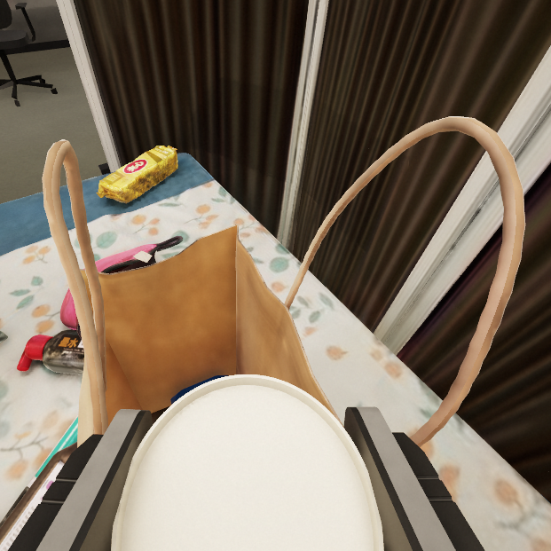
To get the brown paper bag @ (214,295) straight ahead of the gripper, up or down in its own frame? Down
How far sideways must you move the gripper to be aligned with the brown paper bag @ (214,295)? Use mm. 26 millimetres left
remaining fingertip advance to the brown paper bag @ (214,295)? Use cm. Approximately 17.1 centimetres
